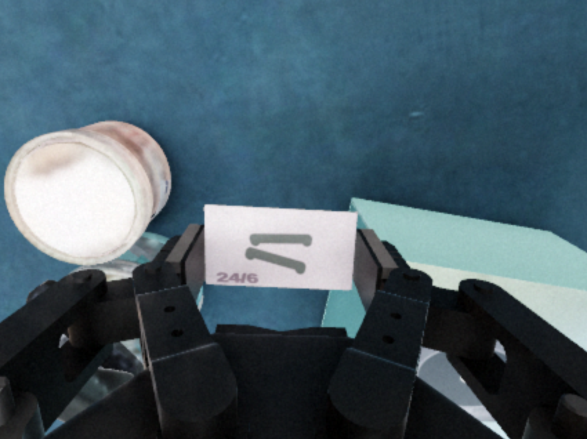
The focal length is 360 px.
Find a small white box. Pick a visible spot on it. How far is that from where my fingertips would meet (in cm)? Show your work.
Where the fingertips would meet: at (280, 250), depth ≈ 15.2 cm
Small white box: at (257, 239), depth ≈ 13.8 cm
Ahead = object depth − fingertip depth = 13.8 − 15.2 = -1.4 cm
Right of the fingertips ≈ -0.9 cm
Down from the fingertips ≈ -0.5 cm
Distance = √(ahead² + right² + down²) = √((-1.4)² + (-0.9)² + (-0.5)²) = 1.7 cm
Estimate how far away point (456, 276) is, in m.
0.192
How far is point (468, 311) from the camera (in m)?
0.097
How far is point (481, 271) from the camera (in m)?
0.195
